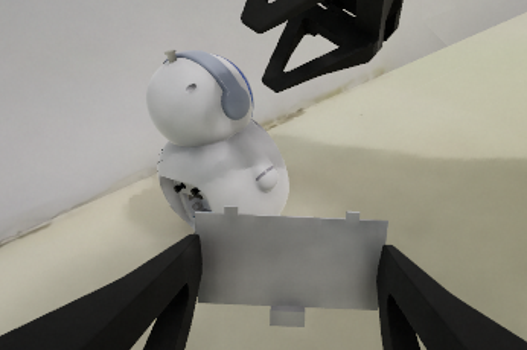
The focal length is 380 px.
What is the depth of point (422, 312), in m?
0.080
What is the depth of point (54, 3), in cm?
44.8
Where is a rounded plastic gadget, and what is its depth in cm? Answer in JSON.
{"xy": [207, 168], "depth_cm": 32.1}
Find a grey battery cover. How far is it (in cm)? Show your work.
Pixel: (273, 262)
Edges: (202, 263), (377, 272)
Size in the image = sqrt((377 - 202)^2 + (272 - 263)^2) = 175 px
Actual size: about 5.4 cm
Distance = focal length * actual size / size in the image = 380 * 5.4 / 175 = 11.7 cm
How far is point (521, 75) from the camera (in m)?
0.608
